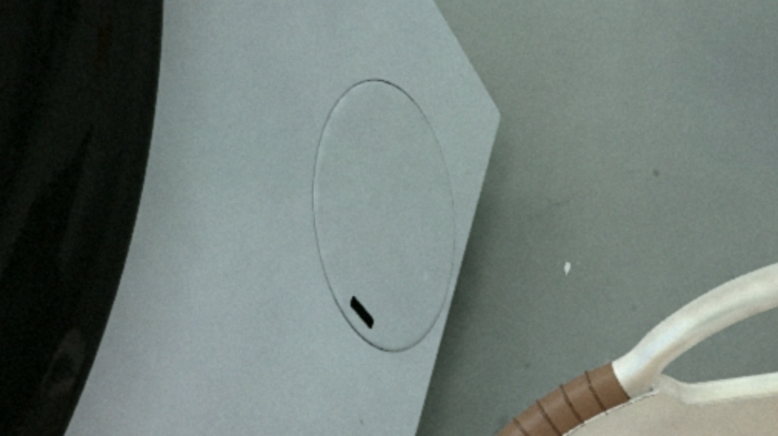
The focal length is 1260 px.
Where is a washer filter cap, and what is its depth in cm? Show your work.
Position in the image: (391, 272)
Opposite edges: (374, 81), (393, 349)
Span in pixels = √((393 − 374)² + (349 − 81)²) = 269 px
True span ≈ 10.8 cm
Distance from the camera = focal length × true span / span in pixels = 1260 × 10.8 / 269 = 50.6 cm
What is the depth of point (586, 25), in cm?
67.4
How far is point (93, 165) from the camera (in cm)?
30.4
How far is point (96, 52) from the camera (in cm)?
30.9
